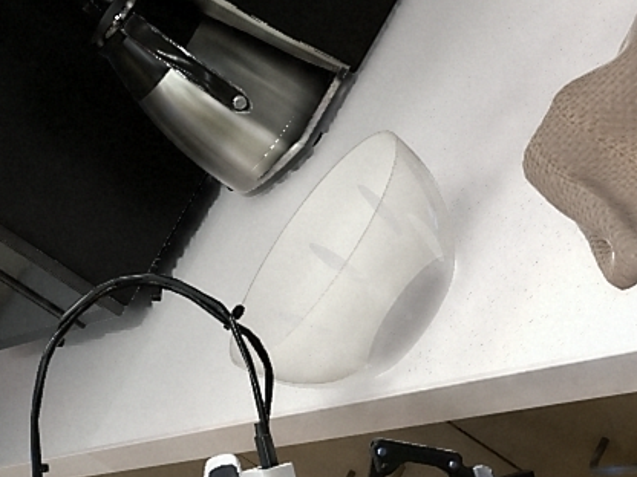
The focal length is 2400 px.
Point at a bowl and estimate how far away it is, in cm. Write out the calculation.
Location: (369, 277)
Endpoints: (277, 382), (432, 175)
Size in the image = √((432 − 277)² + (382 − 175)²) = 259 px
True size ≈ 17.9 cm
Distance from the camera = focal length × true size ÷ size in the image = 2400 × 17.9 ÷ 259 = 165.9 cm
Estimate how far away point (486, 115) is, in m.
1.838
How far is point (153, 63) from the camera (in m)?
2.225
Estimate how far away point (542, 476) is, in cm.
177.7
